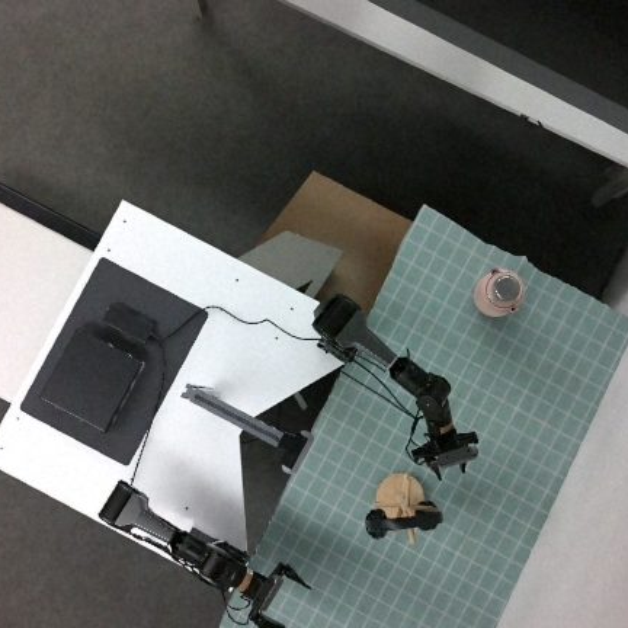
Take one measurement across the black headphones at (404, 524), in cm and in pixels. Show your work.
Actual size ≈ 16.5 cm
Endpoints: (365, 524), (437, 524)
Size in pixels = 437 − 365 = 72 px
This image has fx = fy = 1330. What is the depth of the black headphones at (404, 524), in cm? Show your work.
Depth = focal length × actual size ÷ size in pixels = 1330 × 16.5 ÷ 72 = 304.8 cm
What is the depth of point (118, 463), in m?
3.179
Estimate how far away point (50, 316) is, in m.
3.236
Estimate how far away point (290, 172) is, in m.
4.051
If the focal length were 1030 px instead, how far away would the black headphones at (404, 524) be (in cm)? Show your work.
Depth = focal length × actual size ÷ size in pixels = 1030 × 16.5 ÷ 72 = 236.0 cm
